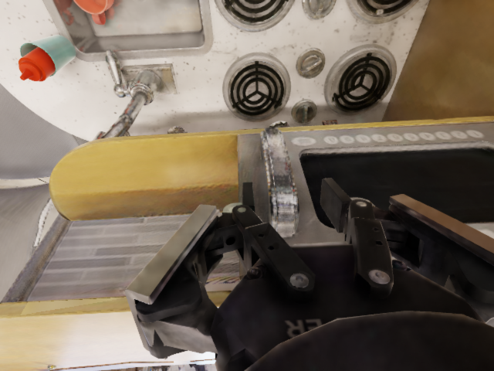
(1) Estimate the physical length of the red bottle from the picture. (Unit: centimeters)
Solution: 5.5 cm.
